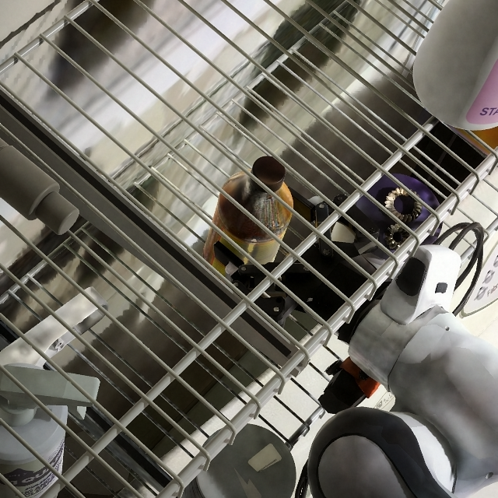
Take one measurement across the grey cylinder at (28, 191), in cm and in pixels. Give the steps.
Real size ~ 3.1 cm
Edge pixels: (14, 208), (44, 172)
Apparent size = sqrt((44 - 14)**2 + (208 - 172)**2) = 47 px
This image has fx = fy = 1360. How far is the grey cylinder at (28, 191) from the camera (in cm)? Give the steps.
Depth = focal length * real size / apparent size = 1360 * 3.1 / 47 = 89.7 cm
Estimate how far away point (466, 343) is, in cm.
115.4
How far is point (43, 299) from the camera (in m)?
1.528
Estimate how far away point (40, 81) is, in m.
1.104
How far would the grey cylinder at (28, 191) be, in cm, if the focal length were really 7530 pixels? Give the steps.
Depth = focal length * real size / apparent size = 7530 * 3.1 / 47 = 496.7 cm
